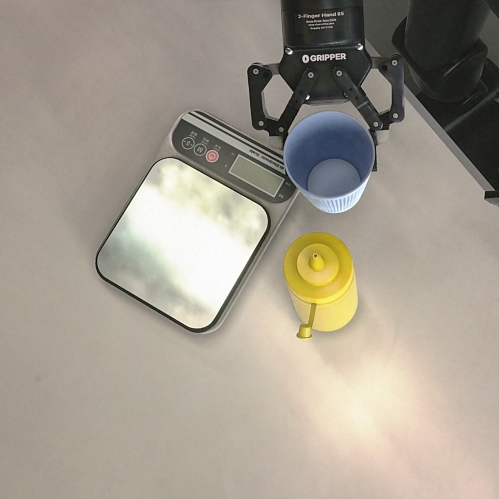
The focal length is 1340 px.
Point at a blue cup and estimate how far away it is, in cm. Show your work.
Pixel: (344, 160)
Opposite edges: (297, 123), (363, 190)
Span in the image = √((363 - 297)² + (190 - 123)²) = 94 px
Actual span ≈ 8.6 cm
Depth = focal length × actual span / span in the image = 1340 × 8.6 / 94 = 122.6 cm
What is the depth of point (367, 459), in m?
1.299
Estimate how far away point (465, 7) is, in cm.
159.1
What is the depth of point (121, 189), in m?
1.387
